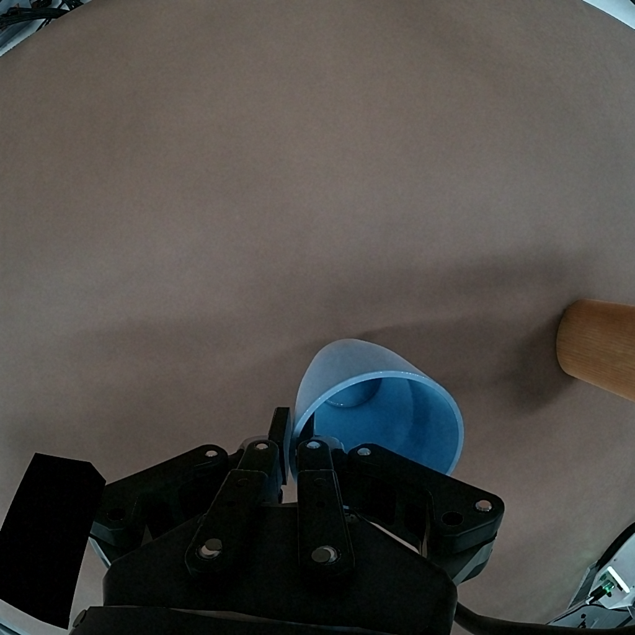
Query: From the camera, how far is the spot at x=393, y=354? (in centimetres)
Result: 16.1 cm
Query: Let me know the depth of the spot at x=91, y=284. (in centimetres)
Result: 24.3 cm
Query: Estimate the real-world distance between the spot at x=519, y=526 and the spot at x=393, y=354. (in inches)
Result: 14.2 in
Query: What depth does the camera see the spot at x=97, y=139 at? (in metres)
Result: 0.225 m
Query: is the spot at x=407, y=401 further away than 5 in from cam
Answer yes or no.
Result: Yes
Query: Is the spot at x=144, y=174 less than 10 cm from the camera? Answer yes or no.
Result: No
